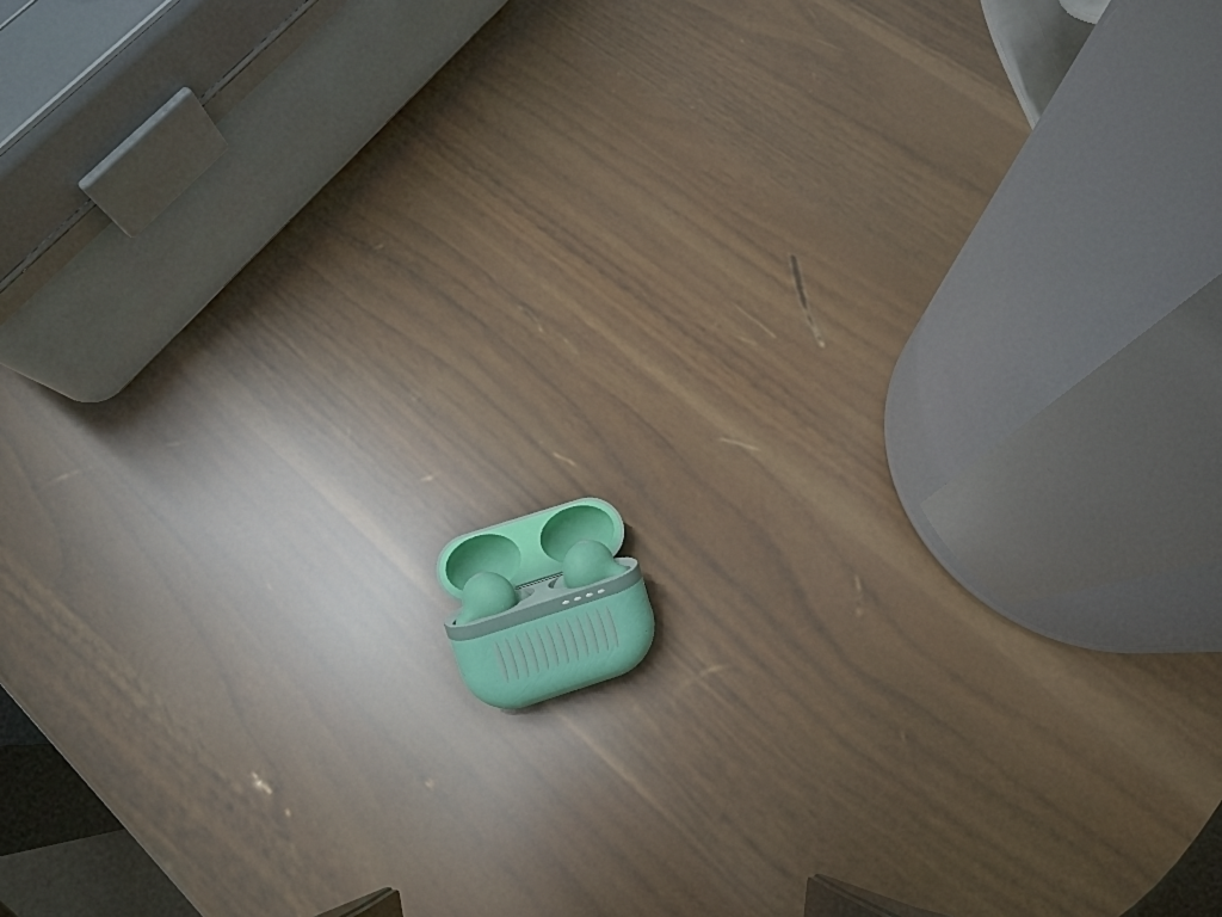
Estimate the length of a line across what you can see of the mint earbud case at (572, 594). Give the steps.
True size ≈ 5.9 cm
Endpoints: (447, 635), (641, 572)
Size in the image = √((641 − 447)² + (635 − 572)²) = 204 px
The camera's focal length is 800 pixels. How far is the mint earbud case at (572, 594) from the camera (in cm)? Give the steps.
Distance = focal length × true size / size in the image = 800 × 5.9 / 204 = 23.1 cm
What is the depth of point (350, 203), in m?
0.305
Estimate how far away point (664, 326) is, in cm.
28.9
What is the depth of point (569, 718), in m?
0.247
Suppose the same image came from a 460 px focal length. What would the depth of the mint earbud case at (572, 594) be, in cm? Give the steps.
Distance = focal length × true size / size in the image = 460 × 5.9 / 204 = 13.3 cm
